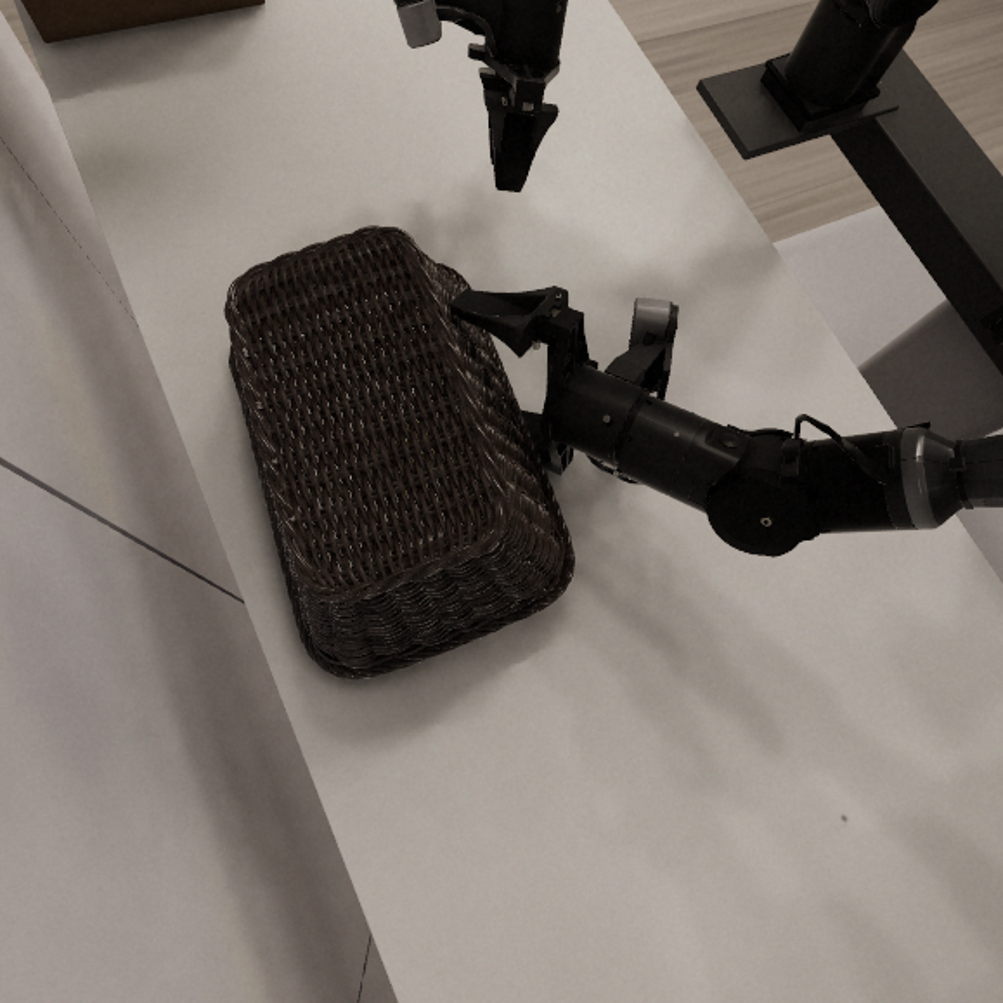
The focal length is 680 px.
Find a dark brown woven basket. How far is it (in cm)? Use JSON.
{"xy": [395, 588], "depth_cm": 39.3}
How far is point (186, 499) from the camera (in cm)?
79.5
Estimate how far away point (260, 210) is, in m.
0.591
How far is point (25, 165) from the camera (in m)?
0.694
